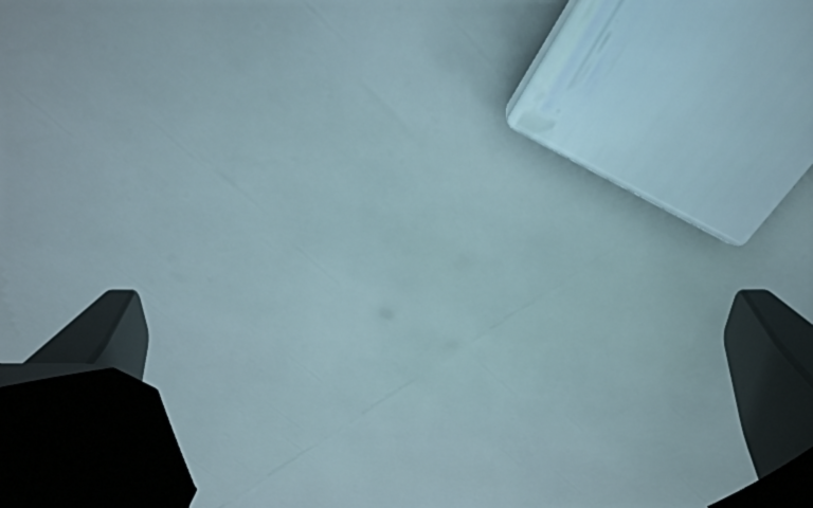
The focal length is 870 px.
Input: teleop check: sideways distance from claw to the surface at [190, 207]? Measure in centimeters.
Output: Taken left-right from the claw, the surface at [190, 207] is located 6.0 cm to the left.
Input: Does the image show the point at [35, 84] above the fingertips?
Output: Yes.
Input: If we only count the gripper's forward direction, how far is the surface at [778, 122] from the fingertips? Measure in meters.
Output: The remaining forward travel before the fingers are even with the surface at [778, 122] is 0.057 m.
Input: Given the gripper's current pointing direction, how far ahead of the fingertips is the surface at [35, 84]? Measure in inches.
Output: Along the gripper's pointing direction, the surface at [35, 84] lies ahead of the fingertips by 3.5 in.
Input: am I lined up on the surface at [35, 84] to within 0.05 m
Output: No.
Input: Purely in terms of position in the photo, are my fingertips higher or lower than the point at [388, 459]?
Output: The fingertips are higher in the photo.
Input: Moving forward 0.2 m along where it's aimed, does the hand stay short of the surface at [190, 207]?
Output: No.
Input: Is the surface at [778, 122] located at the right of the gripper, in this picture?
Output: Yes.
